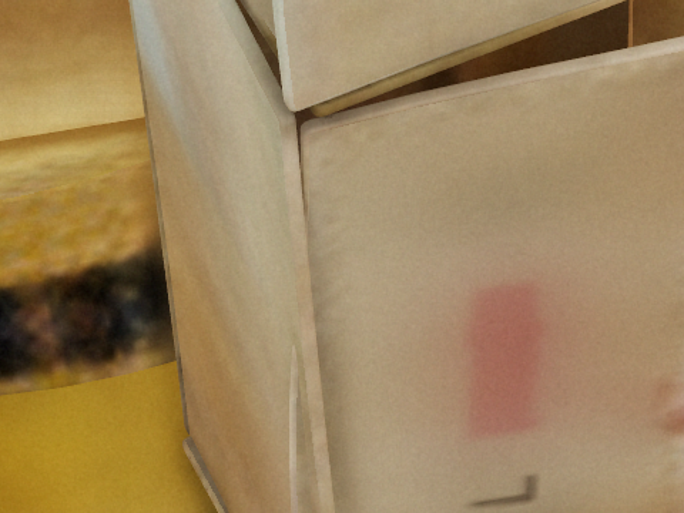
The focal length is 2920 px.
For this image, determine the depth of the point at x=264, y=325. Report lengths in cm.
Maybe 78.6 cm.
How far from the camera would you say the point at x=586, y=462 is (cm)?
Approximately 81.1 cm.
Estimate depth: the point at x=358, y=76. Report lengths in cm.
Somewhere near 67.1 cm.
Along the viewing direction, how far away is the point at x=643, y=389 (cm)?
Roughly 78.7 cm.
Less than 40 cm from the camera: is that where the point at x=180, y=451 is? Write 1 for yes and 0 for no.
0
camera to the point at x=489, y=364 distance pls
Report lengths in cm.
The depth is 76.9 cm.
